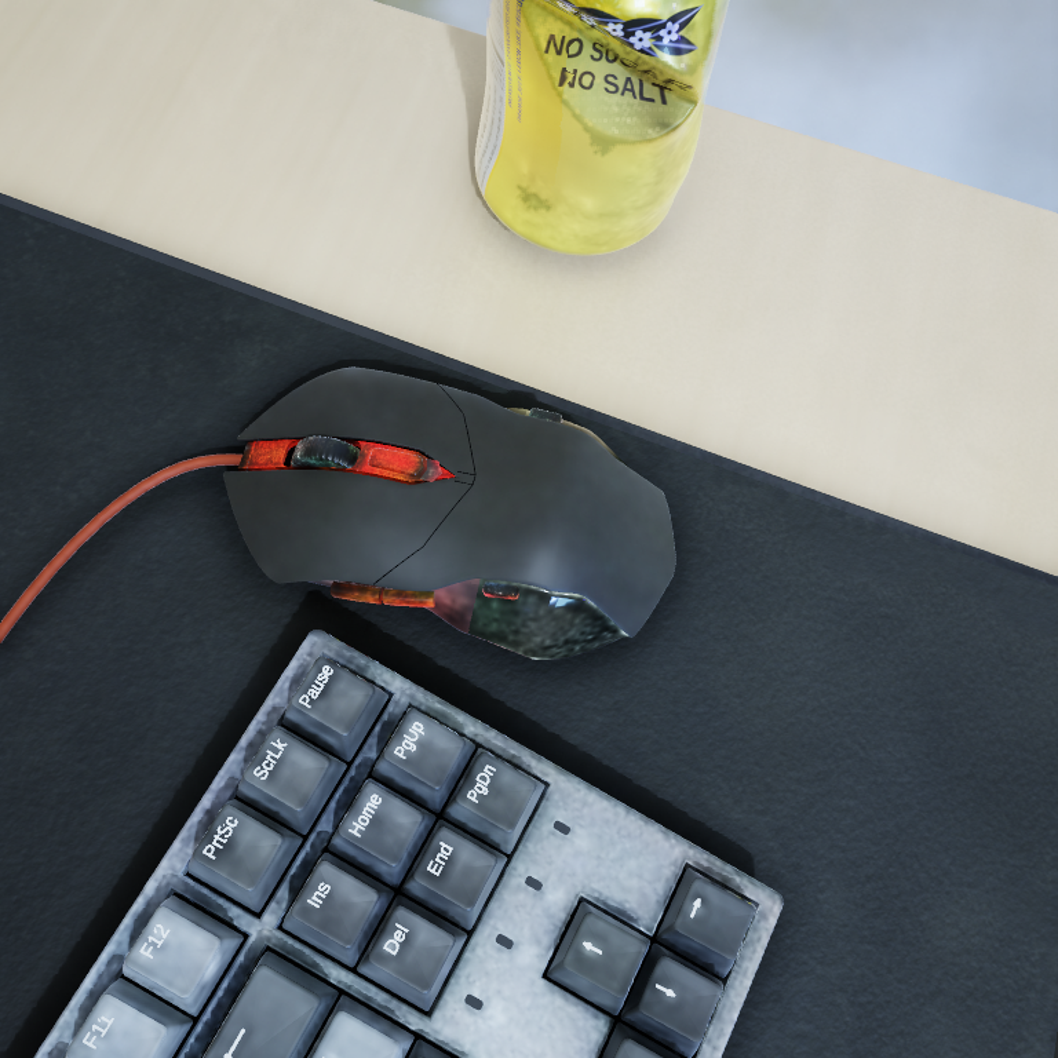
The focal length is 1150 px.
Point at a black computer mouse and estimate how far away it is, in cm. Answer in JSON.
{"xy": [551, 548], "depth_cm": 28.1}
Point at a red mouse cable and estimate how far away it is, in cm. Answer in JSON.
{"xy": [58, 559], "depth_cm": 30.0}
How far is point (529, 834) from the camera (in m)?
0.269
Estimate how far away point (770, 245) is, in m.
0.378
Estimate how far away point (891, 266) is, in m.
0.381
